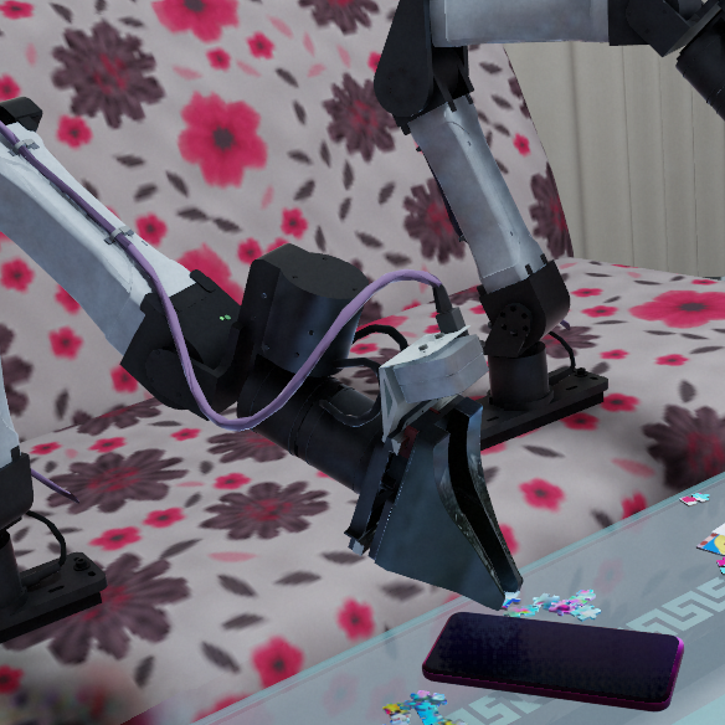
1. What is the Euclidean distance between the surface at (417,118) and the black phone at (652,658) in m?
That's roughly 0.62 meters.
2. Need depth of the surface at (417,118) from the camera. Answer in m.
The camera is 1.27 meters from the surface at (417,118).
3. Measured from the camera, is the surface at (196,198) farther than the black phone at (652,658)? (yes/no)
yes
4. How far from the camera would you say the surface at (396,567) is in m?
0.78 meters or so.
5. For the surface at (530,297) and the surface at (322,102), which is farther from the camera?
That would be the surface at (322,102).
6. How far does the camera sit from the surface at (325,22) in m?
That's 1.80 meters.
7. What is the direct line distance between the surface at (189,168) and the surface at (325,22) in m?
It's about 0.33 meters.
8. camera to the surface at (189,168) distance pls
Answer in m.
Around 1.64 meters.
